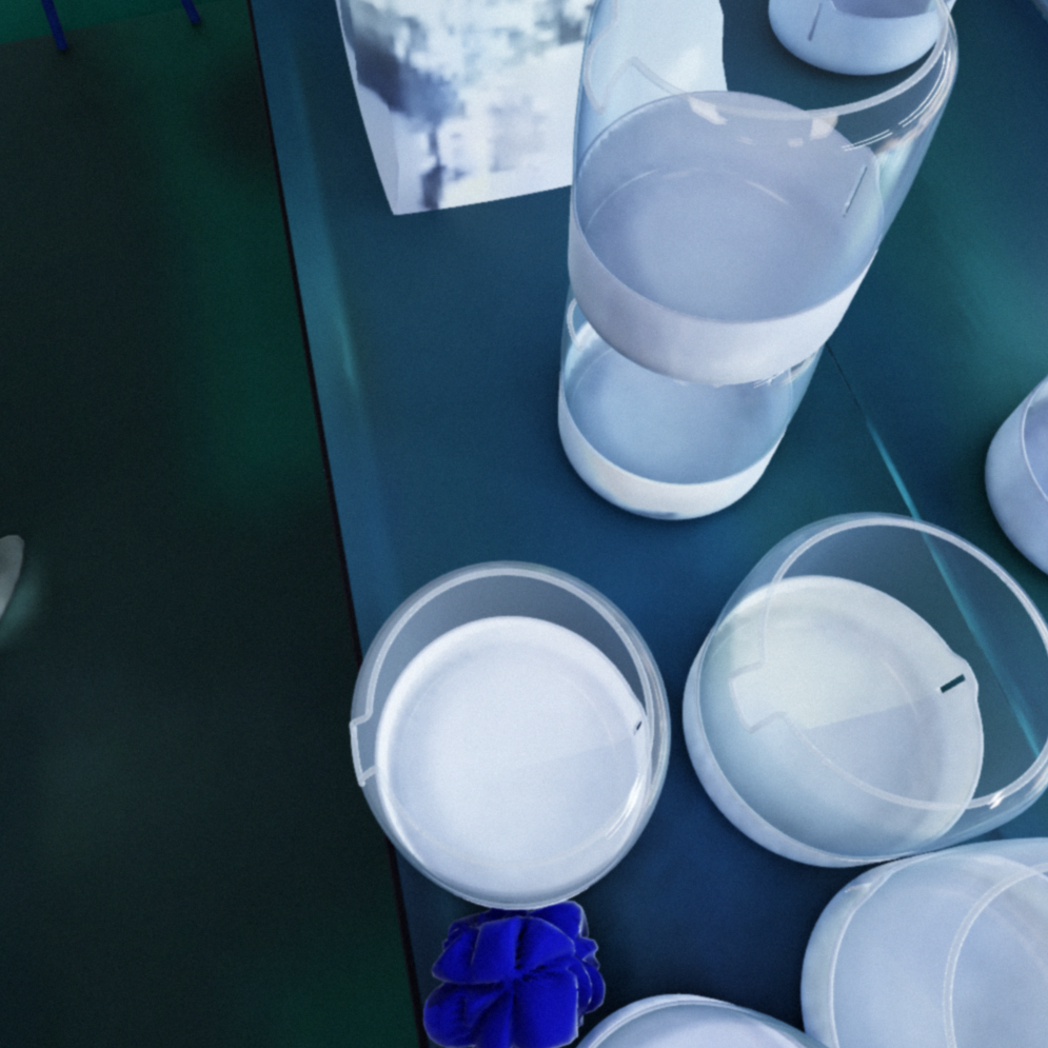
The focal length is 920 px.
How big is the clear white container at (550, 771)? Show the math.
Actual span ≈ 16.7 cm
Opposite edges: (391, 613), (629, 850)
Span in pixels = √((629 − 391)² + (850 − 613)²) = 336 px
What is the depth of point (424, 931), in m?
0.601
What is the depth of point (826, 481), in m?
0.735
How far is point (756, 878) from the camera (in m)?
0.603
